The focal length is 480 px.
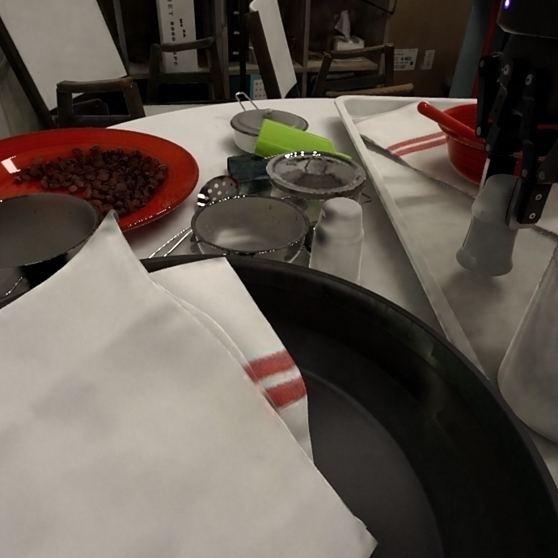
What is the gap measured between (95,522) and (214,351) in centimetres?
7.2

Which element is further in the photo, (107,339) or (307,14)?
(307,14)

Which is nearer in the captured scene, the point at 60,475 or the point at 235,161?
the point at 60,475

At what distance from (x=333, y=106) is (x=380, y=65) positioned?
144.7cm

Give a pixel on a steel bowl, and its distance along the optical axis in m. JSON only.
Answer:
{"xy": [220, 230], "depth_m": 0.422}

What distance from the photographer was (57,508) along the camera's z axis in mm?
160

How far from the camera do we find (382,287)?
15.40 inches

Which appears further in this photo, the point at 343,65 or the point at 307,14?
the point at 343,65

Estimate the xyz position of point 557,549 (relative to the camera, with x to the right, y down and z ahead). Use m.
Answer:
(0.105, 0.102, 0.178)

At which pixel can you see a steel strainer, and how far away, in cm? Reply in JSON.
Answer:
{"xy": [228, 179], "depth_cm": 48.0}

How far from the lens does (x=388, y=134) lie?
616mm

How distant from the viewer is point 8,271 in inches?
11.31

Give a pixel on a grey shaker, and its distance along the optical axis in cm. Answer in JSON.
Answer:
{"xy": [479, 251], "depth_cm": 36.3}

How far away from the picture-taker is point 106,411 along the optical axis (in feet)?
0.583

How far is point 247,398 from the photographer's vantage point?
0.639 feet

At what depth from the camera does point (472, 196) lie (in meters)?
0.512

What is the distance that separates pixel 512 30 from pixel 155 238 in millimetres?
317

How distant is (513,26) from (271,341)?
0.760 ft

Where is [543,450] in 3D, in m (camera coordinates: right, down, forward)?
(0.150, 0.097, 0.268)

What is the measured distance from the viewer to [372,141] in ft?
1.990

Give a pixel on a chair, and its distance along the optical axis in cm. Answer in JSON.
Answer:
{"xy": [73, 30], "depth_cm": 152.9}
